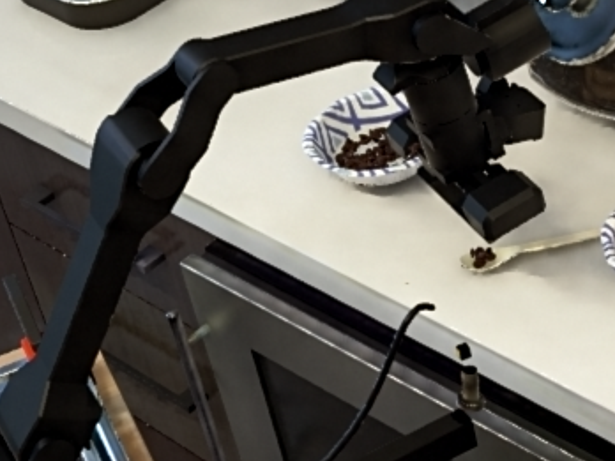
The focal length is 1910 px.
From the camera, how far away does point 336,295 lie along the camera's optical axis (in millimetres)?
1830

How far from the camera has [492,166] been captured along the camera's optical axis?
5.479 feet

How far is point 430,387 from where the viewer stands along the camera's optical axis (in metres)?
1.73

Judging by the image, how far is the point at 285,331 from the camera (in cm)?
185.3

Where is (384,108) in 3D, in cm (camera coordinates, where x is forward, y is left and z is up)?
(195.9, -7.9, 12.5)

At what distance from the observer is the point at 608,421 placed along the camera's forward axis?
1.60 m

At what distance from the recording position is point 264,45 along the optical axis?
4.972ft

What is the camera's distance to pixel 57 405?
1.59 metres

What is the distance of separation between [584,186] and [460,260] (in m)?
0.16

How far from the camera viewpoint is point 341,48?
1543 mm

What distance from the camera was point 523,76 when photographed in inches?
78.42

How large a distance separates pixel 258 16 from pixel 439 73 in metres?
0.62

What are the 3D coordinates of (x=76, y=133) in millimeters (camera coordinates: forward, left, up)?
(2064, 245, 104)

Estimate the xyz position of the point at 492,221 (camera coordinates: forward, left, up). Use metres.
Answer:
(1.609, -0.156, 0.007)
